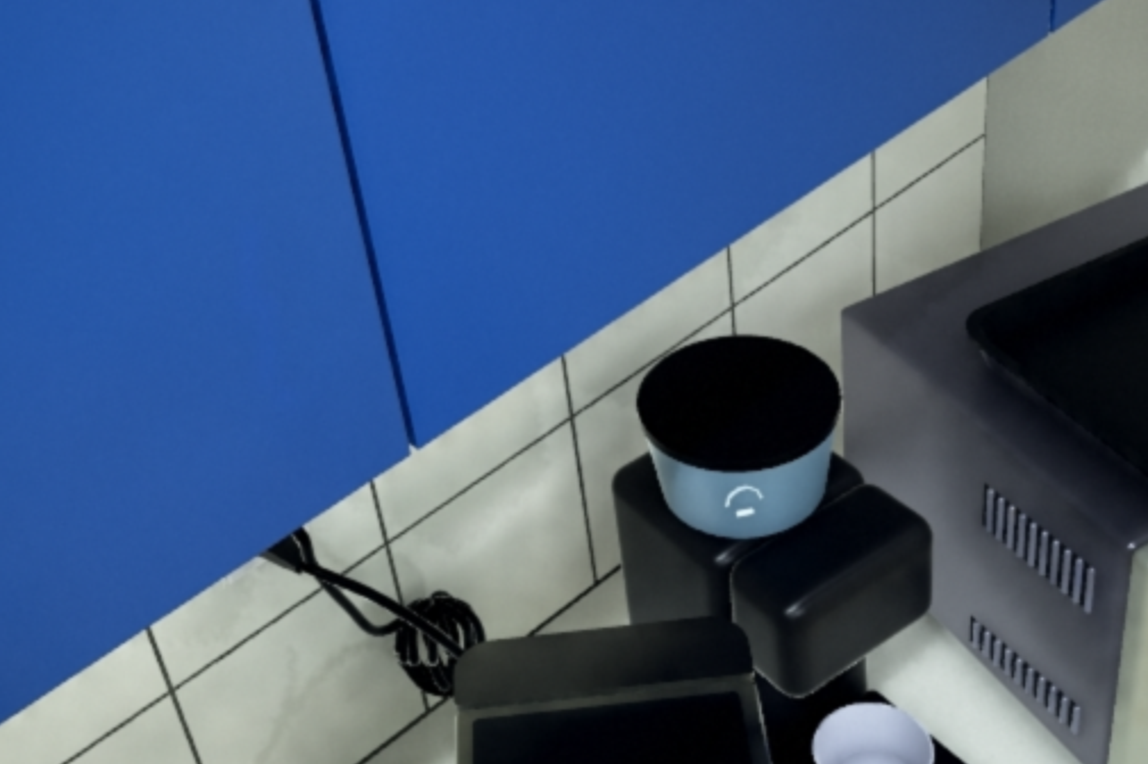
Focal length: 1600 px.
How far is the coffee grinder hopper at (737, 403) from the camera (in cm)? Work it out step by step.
True size ≈ 14.2 cm
Edges: (636, 403), (840, 403)
Size in pixels = 840 - 636 = 204 px
Distance = focal length × true size / size in pixels = 1600 × 14.2 / 204 = 111.4 cm
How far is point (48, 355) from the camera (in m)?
0.56
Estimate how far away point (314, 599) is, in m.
1.24
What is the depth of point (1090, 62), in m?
1.51
